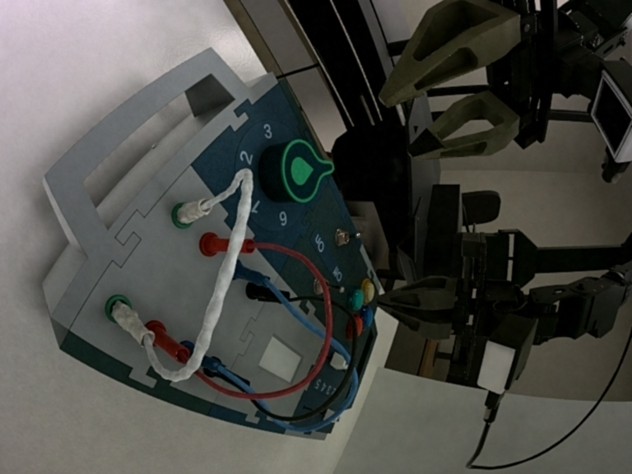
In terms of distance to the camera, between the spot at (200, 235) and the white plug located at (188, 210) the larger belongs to the spot at (200, 235).
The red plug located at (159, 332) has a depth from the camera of 0.110 m.
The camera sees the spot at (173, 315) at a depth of 0.127 m.
